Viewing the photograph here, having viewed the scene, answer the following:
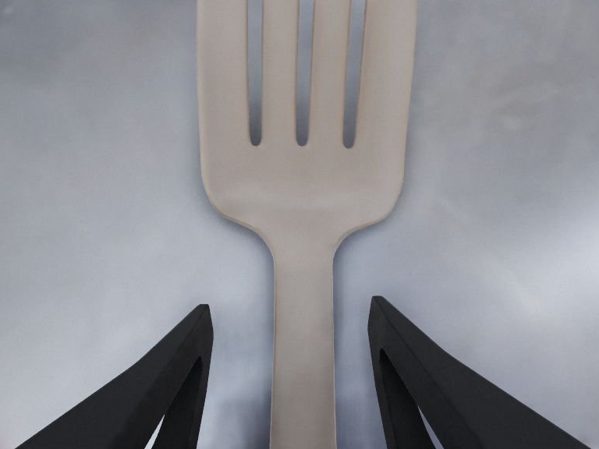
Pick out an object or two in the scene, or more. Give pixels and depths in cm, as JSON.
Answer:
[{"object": "beige slotted spatula", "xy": [345, 192], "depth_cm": 13.6}]

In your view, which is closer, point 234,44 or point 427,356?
point 427,356

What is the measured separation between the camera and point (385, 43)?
0.403 feet

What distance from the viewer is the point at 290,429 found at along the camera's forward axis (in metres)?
0.106

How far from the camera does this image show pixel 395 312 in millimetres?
94

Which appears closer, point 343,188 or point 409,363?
point 409,363

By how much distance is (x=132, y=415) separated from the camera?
2.33 inches

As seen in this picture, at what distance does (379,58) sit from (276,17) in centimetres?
3.7

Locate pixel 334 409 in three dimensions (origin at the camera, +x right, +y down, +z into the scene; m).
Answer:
(0.010, 0.056, 0.109)

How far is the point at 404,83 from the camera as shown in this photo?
0.127 m

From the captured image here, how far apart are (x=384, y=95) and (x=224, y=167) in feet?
0.208

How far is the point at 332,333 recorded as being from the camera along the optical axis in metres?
0.115

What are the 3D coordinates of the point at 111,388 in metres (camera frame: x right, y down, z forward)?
(-0.035, 0.031, 0.066)

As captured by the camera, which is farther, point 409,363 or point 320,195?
point 320,195

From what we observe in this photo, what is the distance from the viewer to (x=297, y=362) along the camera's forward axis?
4.39 inches

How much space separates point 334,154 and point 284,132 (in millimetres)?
20

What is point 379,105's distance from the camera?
129 millimetres

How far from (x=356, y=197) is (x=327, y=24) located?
0.198 ft
